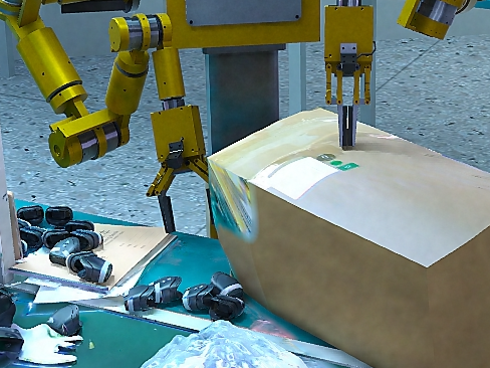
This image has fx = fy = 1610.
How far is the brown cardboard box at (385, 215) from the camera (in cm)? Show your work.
Physical size: about 37.4 cm
Endpoints: (335, 346), (414, 143)
Size in pixels = sqrt((414 - 335)^2 + (346 - 143)^2) = 218 px
Depth = focal length * physical size / size in pixels = 1610 * 37.4 / 218 = 276.2 cm
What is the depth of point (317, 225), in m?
2.602
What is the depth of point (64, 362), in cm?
271.5
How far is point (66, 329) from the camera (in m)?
2.796
